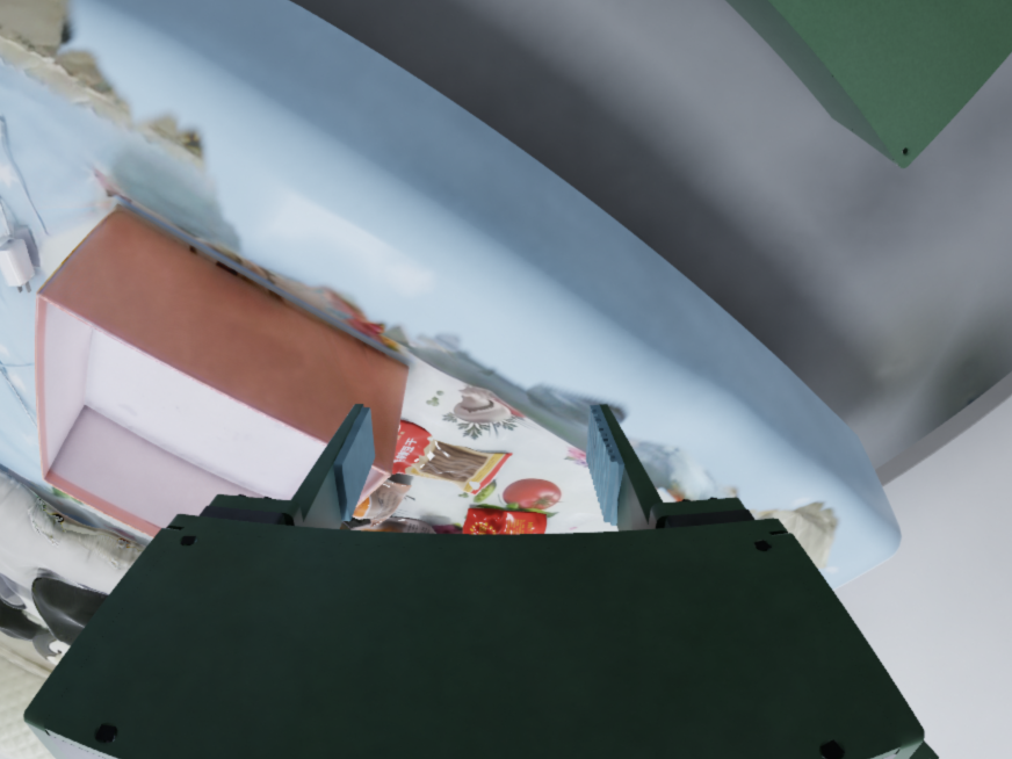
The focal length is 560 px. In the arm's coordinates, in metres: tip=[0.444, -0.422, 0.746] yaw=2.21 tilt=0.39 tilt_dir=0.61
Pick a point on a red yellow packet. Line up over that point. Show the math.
Red yellow packet: pixel (442, 457)
Spot straight below the gripper: (496, 64)
Offset right in the image ≈ -0.048 m
Offset up in the image ≈ -0.276 m
Image right, in the arm's axes = (cos(yaw), sin(yaw)) = (cos(2.21), sin(2.21)) = (-0.597, 0.803)
Image up, in the arm's axes = (-sin(yaw), cos(yaw)) = (-0.803, -0.597)
Move = offset right * image right + offset up * image up = -0.048 * (-0.597, 0.803) + (-0.276) * (-0.803, -0.597) = (0.250, 0.126) m
Goal = tip + move = (0.444, -0.422) + (0.250, 0.126) = (0.694, -0.296) m
Length of the move = sqrt(0.250^2 + 0.126^2) = 0.280 m
Lined up before moving (within 0.02 m)? 0.280 >= 0.02, so no
